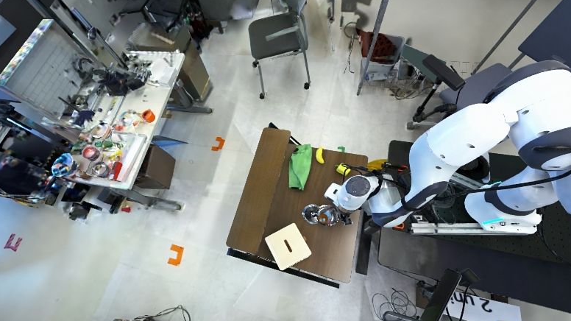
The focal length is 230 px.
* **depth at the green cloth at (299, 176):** 117.2 cm.
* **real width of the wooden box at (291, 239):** 16.7 cm.
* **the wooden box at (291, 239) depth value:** 97.4 cm.
